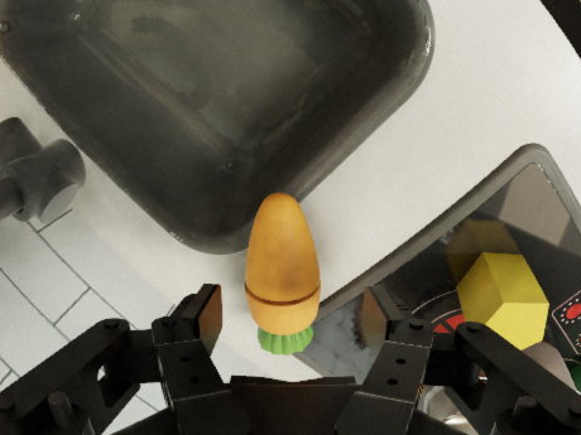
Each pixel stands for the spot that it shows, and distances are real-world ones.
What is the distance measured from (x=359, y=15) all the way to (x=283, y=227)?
0.128 m

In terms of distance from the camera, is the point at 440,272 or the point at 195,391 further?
the point at 440,272

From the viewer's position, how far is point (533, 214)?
0.482 feet

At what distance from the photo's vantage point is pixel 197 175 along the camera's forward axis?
21.9 centimetres

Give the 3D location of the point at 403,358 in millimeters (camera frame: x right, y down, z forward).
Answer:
(27, 35, 78)

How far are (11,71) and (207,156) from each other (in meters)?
0.151

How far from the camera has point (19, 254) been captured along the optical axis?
165 millimetres

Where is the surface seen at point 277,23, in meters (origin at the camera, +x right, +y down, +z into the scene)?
(-0.008, -0.115, 0.187)

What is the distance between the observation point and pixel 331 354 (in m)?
0.218

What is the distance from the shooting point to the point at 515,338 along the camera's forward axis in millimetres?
136

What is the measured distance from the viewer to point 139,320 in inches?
8.00

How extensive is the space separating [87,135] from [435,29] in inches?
7.51

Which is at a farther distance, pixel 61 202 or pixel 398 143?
pixel 61 202

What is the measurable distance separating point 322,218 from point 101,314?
14.2 cm

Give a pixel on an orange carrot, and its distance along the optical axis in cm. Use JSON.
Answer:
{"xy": [277, 262], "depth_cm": 15.1}

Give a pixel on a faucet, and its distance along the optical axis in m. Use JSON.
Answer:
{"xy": [46, 173], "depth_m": 0.163}

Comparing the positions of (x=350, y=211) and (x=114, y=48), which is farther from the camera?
(x=114, y=48)

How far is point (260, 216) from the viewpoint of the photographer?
15.2 centimetres

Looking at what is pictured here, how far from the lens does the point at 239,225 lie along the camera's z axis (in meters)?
0.193
